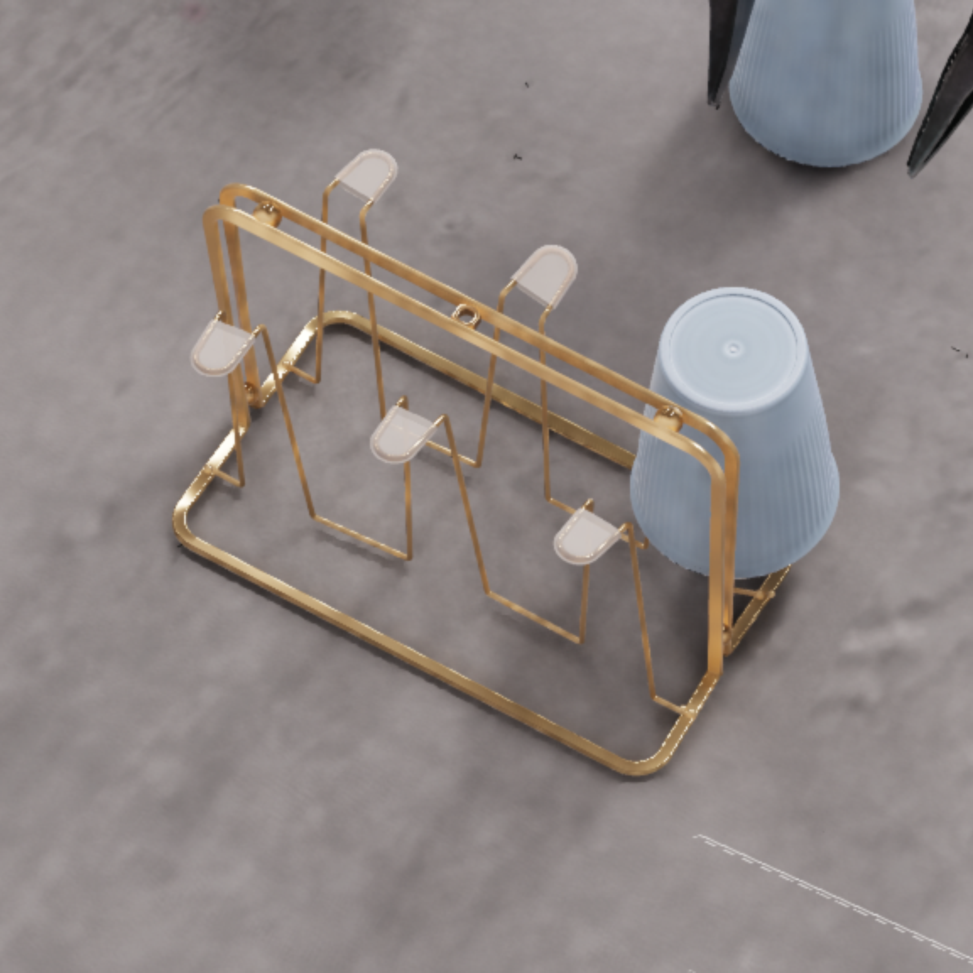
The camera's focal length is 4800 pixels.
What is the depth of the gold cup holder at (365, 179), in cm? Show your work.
Real size ≈ 25.2 cm
Edges: (216, 313), (766, 602)
Size in pixels = sqrt((766 - 216)^2 + (602 - 313)^2) = 621 px
Depth = focal length * real size / size in pixels = 4800 * 25.2 / 621 = 194.8 cm
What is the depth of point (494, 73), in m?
2.102
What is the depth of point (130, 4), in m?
2.111
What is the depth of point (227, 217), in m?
1.846
